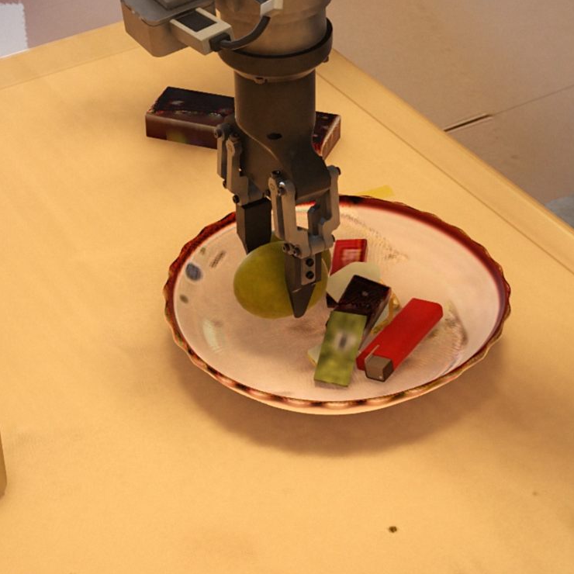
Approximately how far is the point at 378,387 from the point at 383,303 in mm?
64

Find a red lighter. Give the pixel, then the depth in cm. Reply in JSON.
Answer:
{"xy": [375, 356], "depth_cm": 104.1}

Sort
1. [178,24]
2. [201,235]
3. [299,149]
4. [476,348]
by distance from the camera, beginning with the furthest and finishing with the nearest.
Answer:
[201,235], [476,348], [299,149], [178,24]

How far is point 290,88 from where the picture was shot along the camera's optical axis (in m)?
0.931

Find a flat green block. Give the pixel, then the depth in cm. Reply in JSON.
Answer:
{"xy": [335, 366], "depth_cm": 103.9}

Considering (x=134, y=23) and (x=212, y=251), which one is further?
(x=212, y=251)

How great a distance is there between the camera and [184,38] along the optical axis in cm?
85.5

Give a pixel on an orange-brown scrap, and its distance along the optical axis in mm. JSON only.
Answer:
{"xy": [389, 316], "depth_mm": 1063}

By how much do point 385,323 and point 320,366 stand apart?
0.058m

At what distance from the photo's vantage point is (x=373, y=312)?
41.79 inches

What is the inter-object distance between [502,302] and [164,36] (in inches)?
12.66

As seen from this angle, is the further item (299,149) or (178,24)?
(299,149)

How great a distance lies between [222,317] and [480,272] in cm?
18.1

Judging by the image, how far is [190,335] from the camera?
1.054m

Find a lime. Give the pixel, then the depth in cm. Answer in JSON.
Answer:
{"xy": [253, 281], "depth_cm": 102.5}

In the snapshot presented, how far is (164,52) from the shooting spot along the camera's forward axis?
872mm

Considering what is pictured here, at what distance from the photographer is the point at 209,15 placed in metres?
0.858

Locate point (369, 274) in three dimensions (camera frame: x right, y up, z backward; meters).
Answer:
(0.057, 0.009, -1.090)

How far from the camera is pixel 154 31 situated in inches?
33.95

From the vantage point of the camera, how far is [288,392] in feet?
3.379

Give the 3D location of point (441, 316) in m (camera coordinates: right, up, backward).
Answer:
(0.105, -0.020, -1.081)
